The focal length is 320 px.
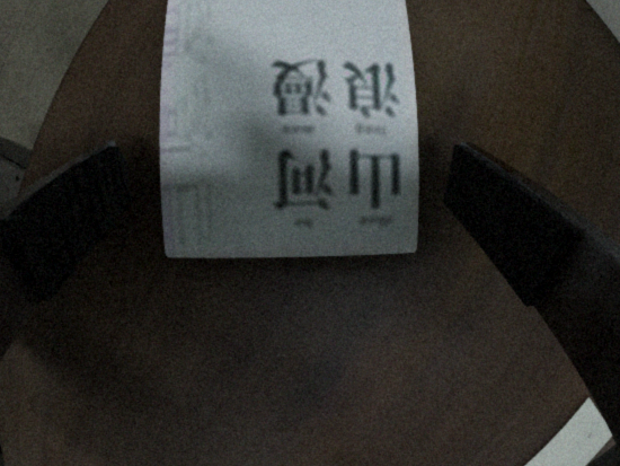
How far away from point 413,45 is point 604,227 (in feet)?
0.47

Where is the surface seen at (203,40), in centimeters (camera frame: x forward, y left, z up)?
(9.4, 3.8, 6.9)

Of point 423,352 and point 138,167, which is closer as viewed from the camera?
point 138,167

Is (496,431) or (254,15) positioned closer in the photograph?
(254,15)

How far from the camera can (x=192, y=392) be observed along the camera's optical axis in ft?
0.39

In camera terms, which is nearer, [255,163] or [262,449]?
[255,163]

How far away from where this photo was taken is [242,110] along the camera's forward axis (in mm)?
101

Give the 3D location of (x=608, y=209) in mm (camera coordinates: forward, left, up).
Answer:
(120, -166, 10)

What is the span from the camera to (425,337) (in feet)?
0.40

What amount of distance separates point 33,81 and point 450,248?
128.7 centimetres

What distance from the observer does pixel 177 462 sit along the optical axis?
12.9cm

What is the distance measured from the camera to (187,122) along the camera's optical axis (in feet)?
0.33

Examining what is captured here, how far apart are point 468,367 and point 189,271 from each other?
12.9 cm

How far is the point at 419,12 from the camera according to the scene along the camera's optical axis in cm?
9.9

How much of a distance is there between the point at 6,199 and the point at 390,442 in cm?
66.7

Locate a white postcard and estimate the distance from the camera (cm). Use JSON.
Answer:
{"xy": [272, 2], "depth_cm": 9.4}

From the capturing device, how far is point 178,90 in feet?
0.32

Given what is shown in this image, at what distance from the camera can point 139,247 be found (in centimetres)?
10.8
